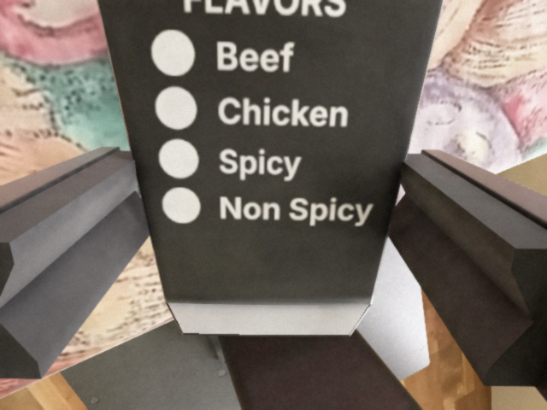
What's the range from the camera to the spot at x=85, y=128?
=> Depth: 12.9 centimeters.
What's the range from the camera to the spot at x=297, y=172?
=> Depth: 9.2 centimeters.
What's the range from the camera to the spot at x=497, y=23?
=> Depth: 17.0 centimeters.
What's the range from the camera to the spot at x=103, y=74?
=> Depth: 12.5 centimeters.
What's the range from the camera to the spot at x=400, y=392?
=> Depth: 33.6 centimeters.
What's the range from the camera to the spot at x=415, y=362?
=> Depth: 79.6 centimeters.
